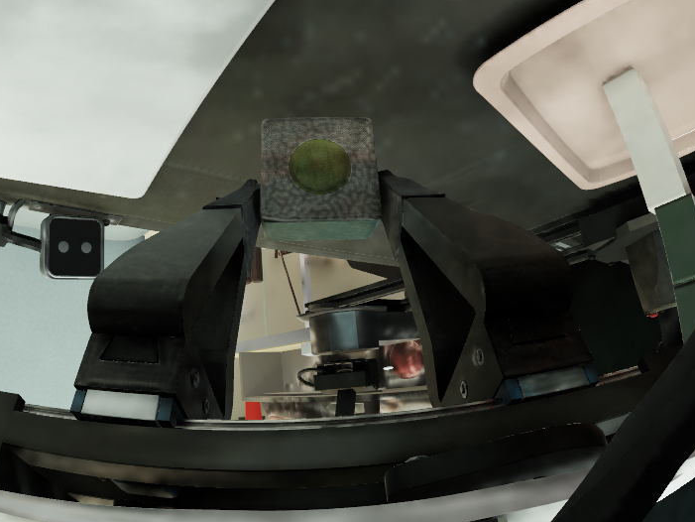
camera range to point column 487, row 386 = 0.079 meters
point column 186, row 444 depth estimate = 0.062 meters
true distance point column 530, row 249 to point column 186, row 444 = 0.073 meters
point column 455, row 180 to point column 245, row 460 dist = 0.281 meters
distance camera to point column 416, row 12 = 0.150 meters
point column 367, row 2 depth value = 0.143 meters
